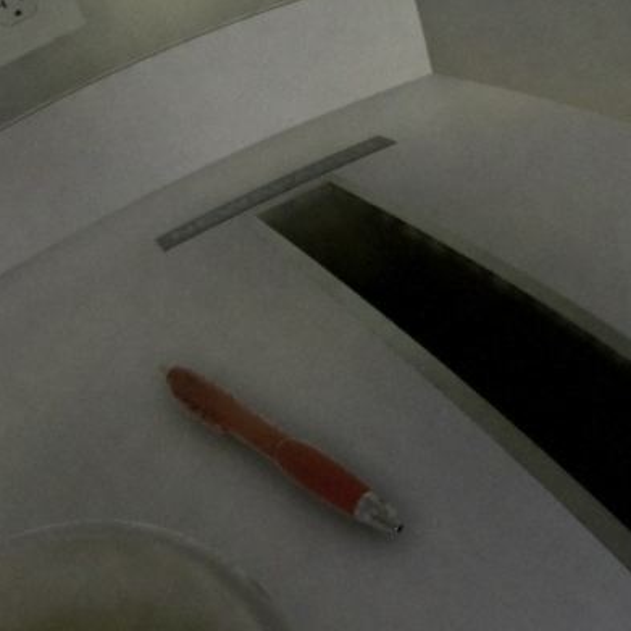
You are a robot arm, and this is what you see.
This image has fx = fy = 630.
Q1. Is the camera more than 57cm away from the spot at (389, 236)? Return a boolean.
A1. False

Q2. Estimate the distance that separates the red pen @ (354, 497) and the spot at (389, 236).
A2. 20.4cm

Q3. For this image, determine the depth of the spot at (318, 455).
A3. 19.5cm

Q4. How far is the red pen @ (354, 497) from where the picture was taken?
A4. 18.0cm

